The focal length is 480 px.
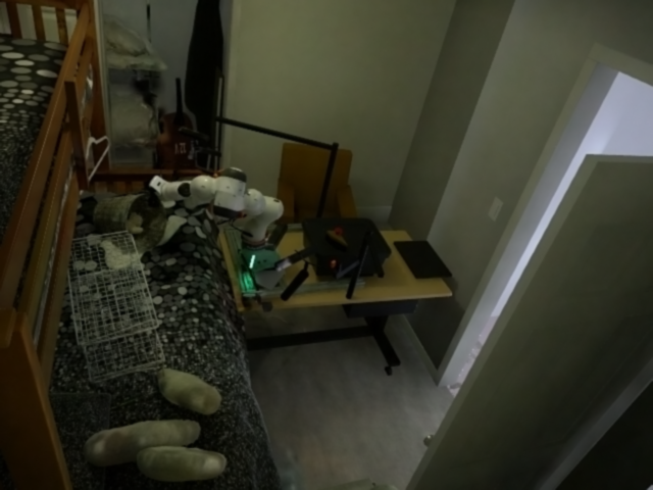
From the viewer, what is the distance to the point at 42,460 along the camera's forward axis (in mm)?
836

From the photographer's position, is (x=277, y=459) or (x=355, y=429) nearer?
(x=277, y=459)

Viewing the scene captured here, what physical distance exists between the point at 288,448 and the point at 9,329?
7.074 ft

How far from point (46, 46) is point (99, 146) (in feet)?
2.151

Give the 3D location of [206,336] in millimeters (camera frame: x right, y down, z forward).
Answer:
(-523, 398, 2091)

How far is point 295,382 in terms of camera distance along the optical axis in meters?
2.911

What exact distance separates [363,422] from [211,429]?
126.7cm

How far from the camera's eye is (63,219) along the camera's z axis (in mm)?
1384

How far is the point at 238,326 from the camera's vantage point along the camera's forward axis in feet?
7.905

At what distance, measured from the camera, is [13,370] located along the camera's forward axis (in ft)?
2.280

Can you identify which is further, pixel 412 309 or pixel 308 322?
pixel 308 322

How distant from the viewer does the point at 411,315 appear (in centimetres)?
336.8

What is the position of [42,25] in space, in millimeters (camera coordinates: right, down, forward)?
(-1310, -1014, 2210)

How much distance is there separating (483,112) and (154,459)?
7.307ft

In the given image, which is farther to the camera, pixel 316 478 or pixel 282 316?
pixel 282 316

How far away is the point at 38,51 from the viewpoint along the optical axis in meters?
1.967

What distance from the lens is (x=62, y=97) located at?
140.0 centimetres

